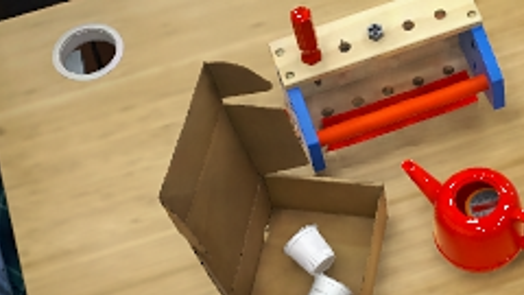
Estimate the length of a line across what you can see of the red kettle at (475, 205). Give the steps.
Physical span ≈ 10.1 cm
Edge pixels: (434, 223), (516, 188)
Span in the image = √((516 - 434)² + (223 - 188)²) = 89 px
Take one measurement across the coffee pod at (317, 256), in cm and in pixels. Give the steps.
Physical span ≈ 5.8 cm
Edge pixels: (295, 234), (329, 268)
Span in the image = √((329 - 295)² + (268 - 234)²) = 48 px
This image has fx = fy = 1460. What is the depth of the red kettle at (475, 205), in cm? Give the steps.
Depth = focal length · physical span / span in the image = 1460 · 10.1 / 89 = 165.7 cm
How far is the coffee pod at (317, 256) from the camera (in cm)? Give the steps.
Depth = focal length · physical span / span in the image = 1460 · 5.8 / 48 = 176.4 cm
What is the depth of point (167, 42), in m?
1.897
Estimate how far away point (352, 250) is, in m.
1.726
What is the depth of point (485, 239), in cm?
164.4
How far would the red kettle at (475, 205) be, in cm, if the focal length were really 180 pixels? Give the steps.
Depth = focal length · physical span / span in the image = 180 · 10.1 / 89 = 20.4 cm
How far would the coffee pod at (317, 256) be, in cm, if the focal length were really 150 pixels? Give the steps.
Depth = focal length · physical span / span in the image = 150 · 5.8 / 48 = 18.1 cm
